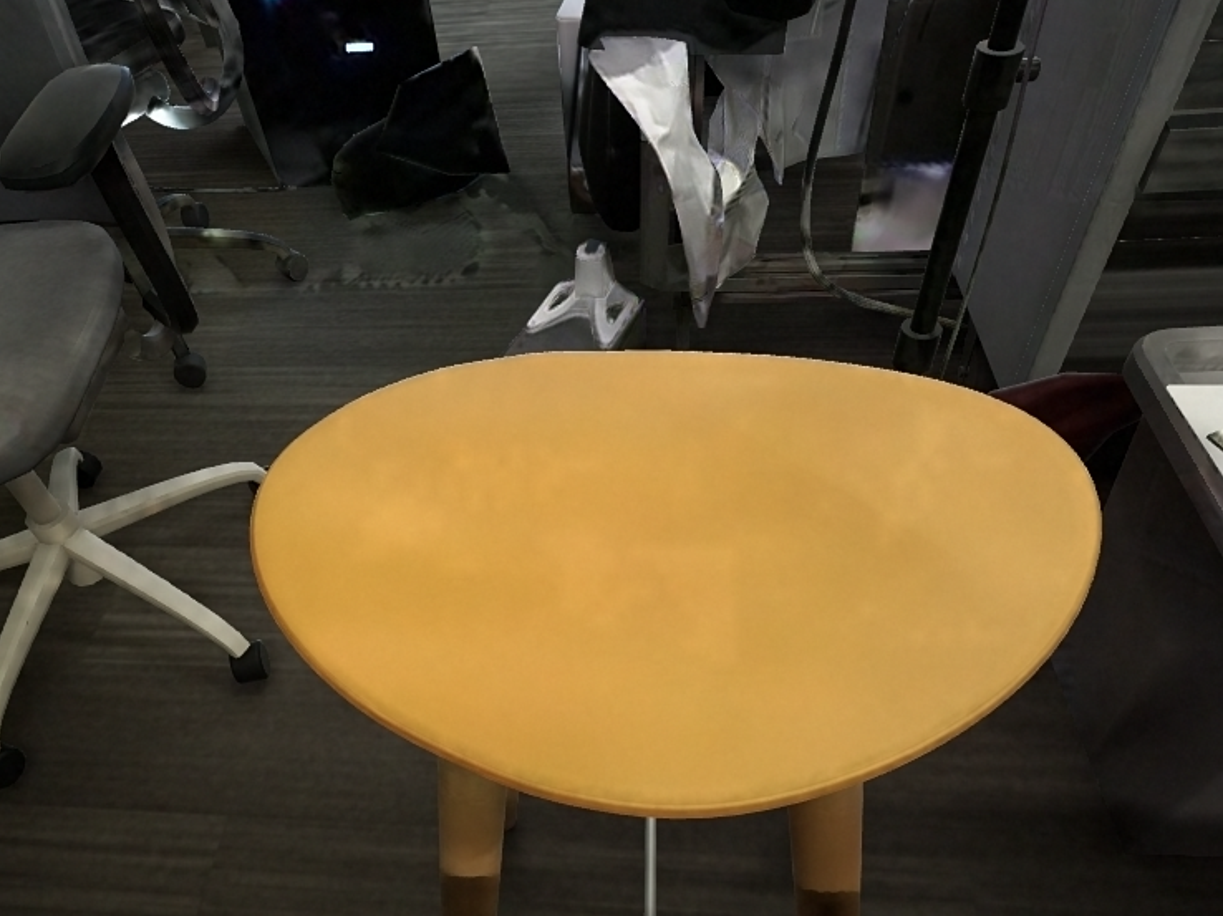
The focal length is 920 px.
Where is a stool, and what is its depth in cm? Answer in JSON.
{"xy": [635, 572], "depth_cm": 48.5}
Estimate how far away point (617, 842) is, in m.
1.237
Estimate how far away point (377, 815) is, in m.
1.293
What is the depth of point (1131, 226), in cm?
111.6
